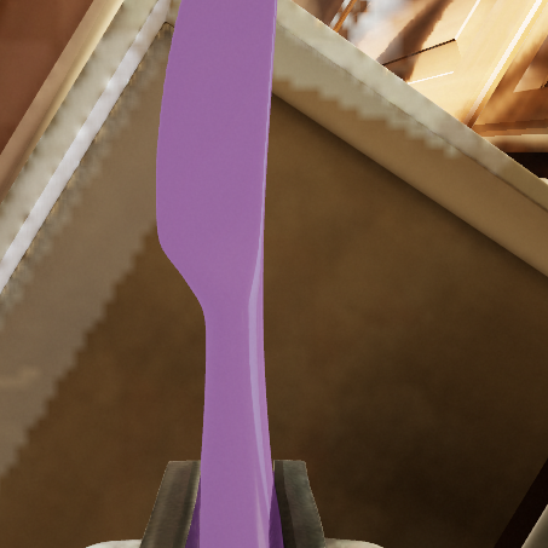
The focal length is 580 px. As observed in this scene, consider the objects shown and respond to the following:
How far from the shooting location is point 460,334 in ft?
1.024

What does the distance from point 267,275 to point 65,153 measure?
134 millimetres

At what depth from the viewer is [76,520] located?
283mm

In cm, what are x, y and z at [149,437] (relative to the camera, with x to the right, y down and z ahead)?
(-5.9, 7.6, 28.3)

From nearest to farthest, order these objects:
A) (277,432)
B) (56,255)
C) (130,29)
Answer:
1. (130,29)
2. (56,255)
3. (277,432)

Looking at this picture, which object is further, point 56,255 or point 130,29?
point 56,255

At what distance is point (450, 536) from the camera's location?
13.25 inches

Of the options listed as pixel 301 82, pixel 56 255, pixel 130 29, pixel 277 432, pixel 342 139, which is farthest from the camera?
pixel 277 432

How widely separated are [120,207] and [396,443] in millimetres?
185

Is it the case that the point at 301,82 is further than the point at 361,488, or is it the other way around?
the point at 361,488

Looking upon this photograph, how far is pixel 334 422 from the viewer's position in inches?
12.01

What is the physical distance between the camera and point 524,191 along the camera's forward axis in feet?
0.664

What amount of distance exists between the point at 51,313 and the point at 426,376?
188mm

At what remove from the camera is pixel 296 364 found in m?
0.293

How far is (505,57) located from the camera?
1.061 feet

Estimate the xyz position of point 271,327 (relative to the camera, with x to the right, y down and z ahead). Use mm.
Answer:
(-2, 25, 286)

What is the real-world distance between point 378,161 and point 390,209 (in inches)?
1.00

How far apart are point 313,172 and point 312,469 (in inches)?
5.88

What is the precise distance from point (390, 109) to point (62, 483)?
0.724ft

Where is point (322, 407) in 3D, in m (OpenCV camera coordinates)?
(0.024, 0.065, 0.302)

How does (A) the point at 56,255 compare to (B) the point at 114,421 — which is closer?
(A) the point at 56,255

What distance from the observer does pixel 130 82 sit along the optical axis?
245 millimetres

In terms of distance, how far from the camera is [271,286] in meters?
0.281
